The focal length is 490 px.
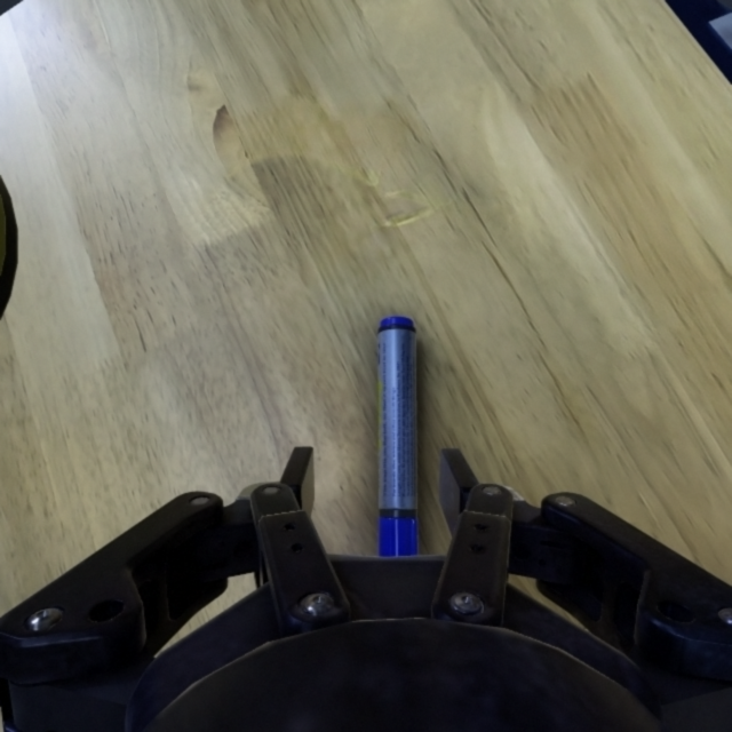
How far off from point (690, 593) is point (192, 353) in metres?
0.22

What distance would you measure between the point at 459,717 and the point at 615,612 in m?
0.09

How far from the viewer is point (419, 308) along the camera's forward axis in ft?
0.83

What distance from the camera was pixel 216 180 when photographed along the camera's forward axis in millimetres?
277

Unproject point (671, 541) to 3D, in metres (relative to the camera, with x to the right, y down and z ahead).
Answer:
(0.139, 0.080, 0.223)

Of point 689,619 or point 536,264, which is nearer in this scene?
point 689,619

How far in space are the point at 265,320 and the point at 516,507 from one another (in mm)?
163

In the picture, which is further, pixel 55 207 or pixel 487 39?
pixel 487 39

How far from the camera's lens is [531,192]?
270 millimetres

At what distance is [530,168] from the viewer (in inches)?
10.77

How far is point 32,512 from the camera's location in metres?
0.23

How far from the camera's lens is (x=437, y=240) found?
0.866ft

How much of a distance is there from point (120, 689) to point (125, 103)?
315mm

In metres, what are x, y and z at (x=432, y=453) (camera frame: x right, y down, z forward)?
(0.032, 0.042, 0.235)

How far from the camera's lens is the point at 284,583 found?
0.09 meters

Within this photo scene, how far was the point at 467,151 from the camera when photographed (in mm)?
278
